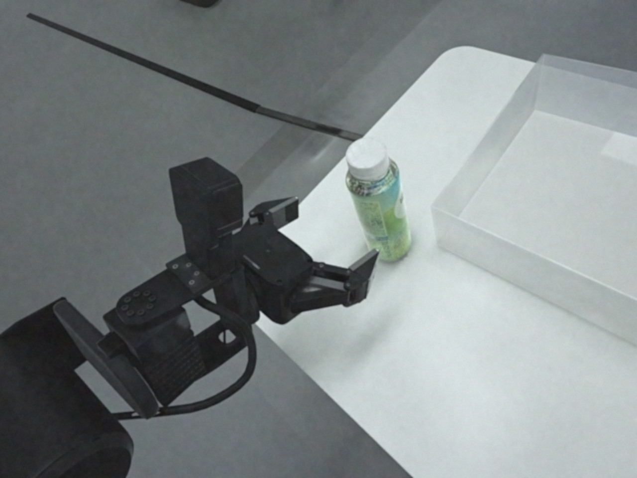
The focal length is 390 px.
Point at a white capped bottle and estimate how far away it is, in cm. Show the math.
Location: (389, 214)
Opposite edges: (357, 218), (405, 204)
Size in the image = √((405 − 357)² + (218 − 204)²) = 50 px
Real size ≈ 5.4 cm
Distance from the camera = focal length × real size ÷ size in the image = 390 × 5.4 ÷ 50 = 42.1 cm
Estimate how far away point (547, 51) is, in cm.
164.1
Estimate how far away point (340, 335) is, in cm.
48.0
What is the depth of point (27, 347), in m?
0.273
